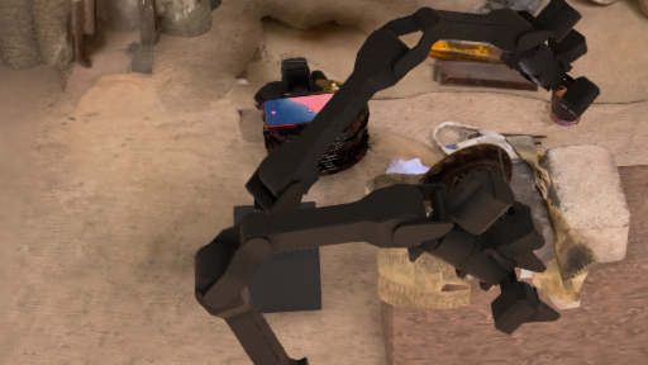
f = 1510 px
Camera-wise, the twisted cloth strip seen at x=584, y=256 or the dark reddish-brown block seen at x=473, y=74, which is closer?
the twisted cloth strip
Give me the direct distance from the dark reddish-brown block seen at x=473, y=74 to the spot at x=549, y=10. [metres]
around 0.52 m
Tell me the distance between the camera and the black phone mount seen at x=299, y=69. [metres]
around 2.84 m
